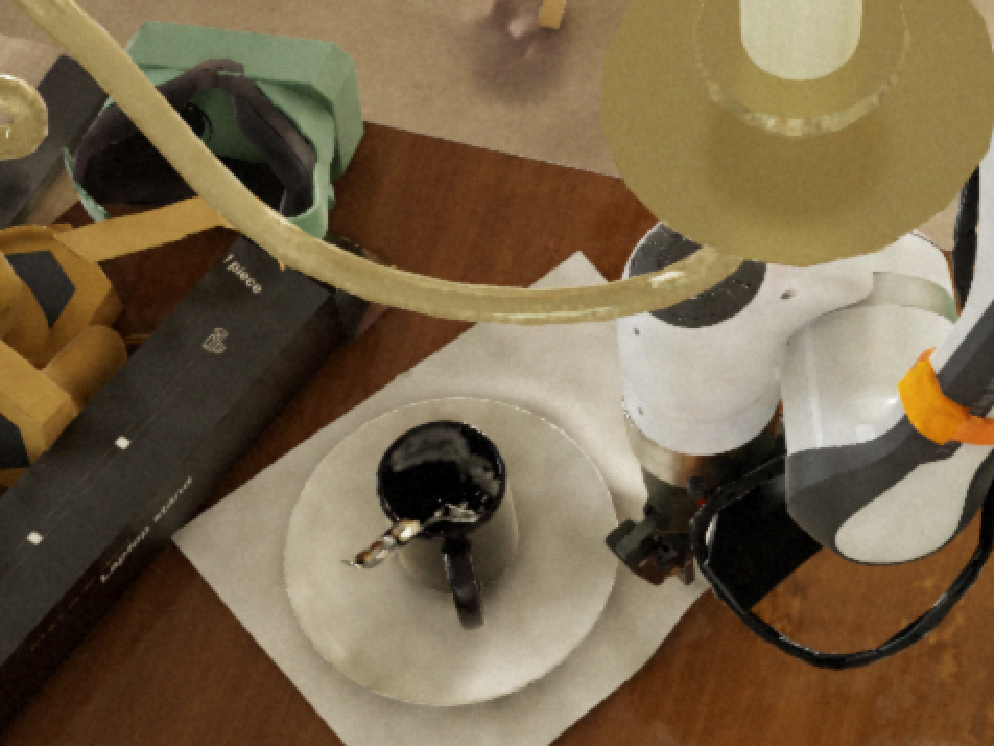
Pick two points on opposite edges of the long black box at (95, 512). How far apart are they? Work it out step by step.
Actual size ≈ 10.2 cm
Opposite edges: (37, 459), (150, 562)
Size in the image = √((150 - 37)² + (562 - 459)²) = 153 px
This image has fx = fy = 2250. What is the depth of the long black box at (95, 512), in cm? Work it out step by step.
Distance from the camera = focal length × actual size / size in the image = 2250 × 10.2 / 153 = 150.0 cm
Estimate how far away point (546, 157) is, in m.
2.581
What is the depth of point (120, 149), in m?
1.601
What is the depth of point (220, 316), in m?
1.523
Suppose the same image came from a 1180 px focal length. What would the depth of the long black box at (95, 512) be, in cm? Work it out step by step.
Distance from the camera = focal length × actual size / size in the image = 1180 × 10.2 / 153 = 78.7 cm
